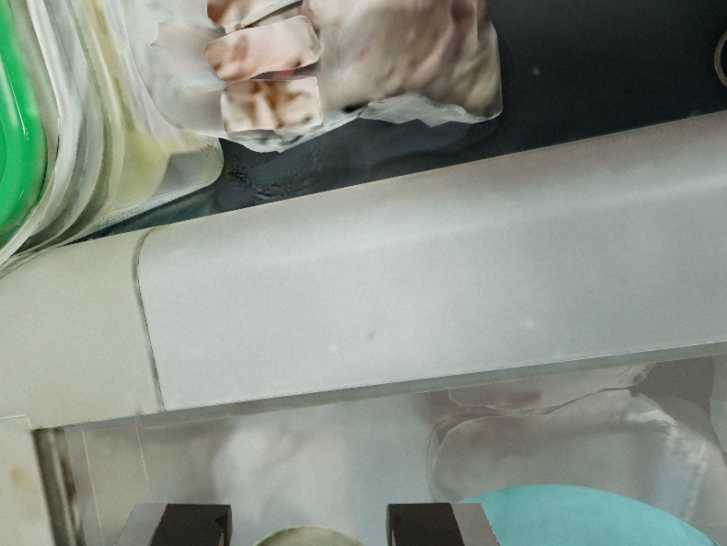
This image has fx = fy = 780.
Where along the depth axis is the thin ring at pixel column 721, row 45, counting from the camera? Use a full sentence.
In camera coordinates, the thin ring at pixel column 721, row 45 has a depth of 38.5 centimetres.
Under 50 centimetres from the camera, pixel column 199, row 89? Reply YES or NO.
YES
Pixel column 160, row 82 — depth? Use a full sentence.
The camera's distance to pixel column 160, row 82 comes out to 32.1 centimetres.
